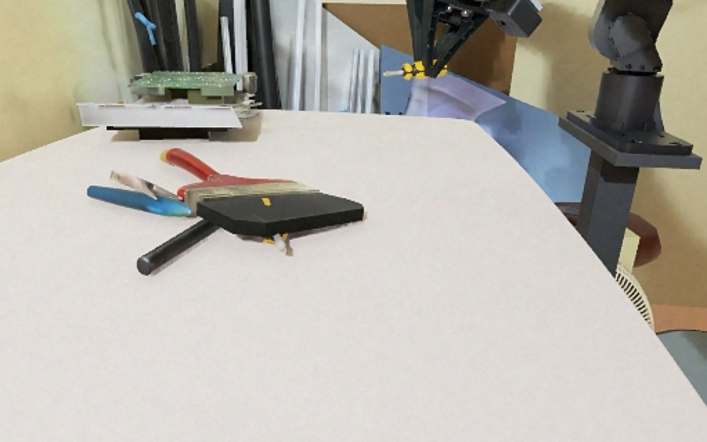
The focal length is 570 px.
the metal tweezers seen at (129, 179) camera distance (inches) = 16.9
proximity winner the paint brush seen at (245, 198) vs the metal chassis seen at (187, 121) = paint brush
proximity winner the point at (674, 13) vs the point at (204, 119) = point at (204, 119)
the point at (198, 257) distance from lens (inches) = 13.0
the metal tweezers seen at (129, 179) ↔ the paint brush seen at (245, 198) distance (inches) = 4.5
